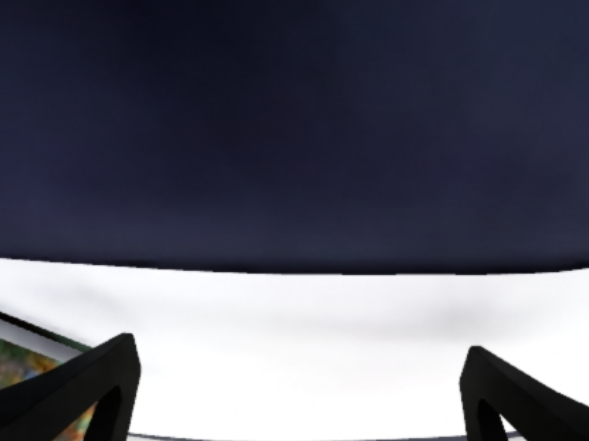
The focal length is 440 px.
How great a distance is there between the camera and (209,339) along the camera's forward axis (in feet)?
0.413

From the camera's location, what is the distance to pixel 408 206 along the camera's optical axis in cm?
7.3

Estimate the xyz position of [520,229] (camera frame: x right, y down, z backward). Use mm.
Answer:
(43, 2, -77)

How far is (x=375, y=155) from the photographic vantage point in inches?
2.49

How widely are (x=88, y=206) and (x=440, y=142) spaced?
0.061 metres

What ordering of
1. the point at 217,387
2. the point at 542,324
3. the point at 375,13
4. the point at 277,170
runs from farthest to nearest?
the point at 217,387 > the point at 542,324 > the point at 277,170 > the point at 375,13

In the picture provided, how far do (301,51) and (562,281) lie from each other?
0.079 metres

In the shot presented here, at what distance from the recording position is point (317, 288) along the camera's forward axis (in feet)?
0.308

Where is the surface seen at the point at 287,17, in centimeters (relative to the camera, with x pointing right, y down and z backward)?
(-0.1, -2.3, -4.6)

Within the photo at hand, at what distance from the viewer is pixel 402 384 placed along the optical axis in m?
0.159

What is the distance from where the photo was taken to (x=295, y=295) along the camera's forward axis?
0.097 m

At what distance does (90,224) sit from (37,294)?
0.046 metres

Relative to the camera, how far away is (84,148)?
0.209 feet

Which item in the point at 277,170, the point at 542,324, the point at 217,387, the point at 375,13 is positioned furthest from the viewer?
the point at 217,387

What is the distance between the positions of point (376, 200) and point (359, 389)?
0.382 feet

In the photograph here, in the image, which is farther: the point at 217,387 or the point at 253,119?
the point at 217,387

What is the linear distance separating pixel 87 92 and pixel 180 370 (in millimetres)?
128

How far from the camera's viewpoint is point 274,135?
0.200ft

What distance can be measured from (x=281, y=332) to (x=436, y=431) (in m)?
0.213

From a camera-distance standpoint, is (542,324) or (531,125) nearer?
(531,125)

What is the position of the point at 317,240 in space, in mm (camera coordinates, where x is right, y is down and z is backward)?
(4, 4, -82)

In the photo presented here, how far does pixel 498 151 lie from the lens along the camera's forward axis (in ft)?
0.199
